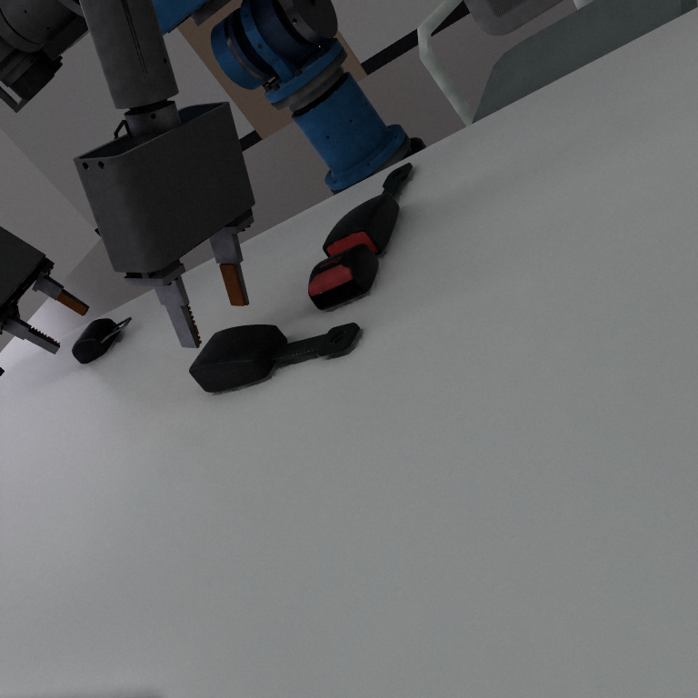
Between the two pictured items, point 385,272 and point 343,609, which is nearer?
point 343,609

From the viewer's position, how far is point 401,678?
329 mm

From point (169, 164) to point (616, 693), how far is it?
0.435 metres

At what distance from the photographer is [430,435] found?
441 mm

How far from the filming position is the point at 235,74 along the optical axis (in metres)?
1.054

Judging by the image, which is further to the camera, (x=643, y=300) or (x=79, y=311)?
(x=79, y=311)

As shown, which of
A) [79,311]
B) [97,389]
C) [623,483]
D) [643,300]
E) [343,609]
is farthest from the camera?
[79,311]

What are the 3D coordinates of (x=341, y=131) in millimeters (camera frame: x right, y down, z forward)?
(-10, -295, 1067)

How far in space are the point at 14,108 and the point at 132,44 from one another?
0.787 meters

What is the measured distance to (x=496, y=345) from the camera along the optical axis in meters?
0.467

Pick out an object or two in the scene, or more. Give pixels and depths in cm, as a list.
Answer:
- black seat belt buckle (235, 366): 62.4 cm

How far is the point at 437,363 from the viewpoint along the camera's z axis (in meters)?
0.492

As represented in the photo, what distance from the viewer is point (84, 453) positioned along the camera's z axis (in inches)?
29.70

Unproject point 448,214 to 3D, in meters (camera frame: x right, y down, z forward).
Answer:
(0.082, -0.111, 0.650)

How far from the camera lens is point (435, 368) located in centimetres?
48.9

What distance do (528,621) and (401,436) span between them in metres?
0.161

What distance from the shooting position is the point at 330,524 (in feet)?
1.433

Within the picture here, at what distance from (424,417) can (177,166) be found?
259 millimetres
